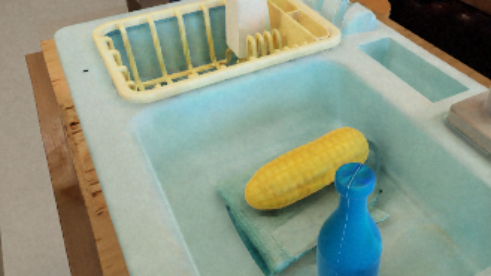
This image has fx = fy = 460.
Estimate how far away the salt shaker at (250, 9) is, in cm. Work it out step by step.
Physical size ≈ 3.9 cm
Edge pixels: (225, 13), (266, 8)
Apparent size = √((266 − 225)² + (13 − 8)²) = 41 px
Distance = focal length × physical size ÷ apparent size = 460 × 3.9 ÷ 41 = 43.8 cm
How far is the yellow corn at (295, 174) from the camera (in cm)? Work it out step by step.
Physical size ≈ 8.8 cm
Edge pixels: (246, 199), (365, 140)
Apparent size = √((365 − 246)² + (199 − 140)²) = 133 px
Distance = focal length × physical size ÷ apparent size = 460 × 8.8 ÷ 133 = 30.4 cm
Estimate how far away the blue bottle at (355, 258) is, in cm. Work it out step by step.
Physical size ≈ 3.2 cm
Edge pixels: (316, 258), (380, 258)
Apparent size = 380 − 316 = 64 px
Distance = focal length × physical size ÷ apparent size = 460 × 3.2 ÷ 64 = 23.0 cm
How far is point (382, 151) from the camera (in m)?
0.345
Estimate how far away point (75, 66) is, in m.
0.361
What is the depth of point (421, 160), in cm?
30.5
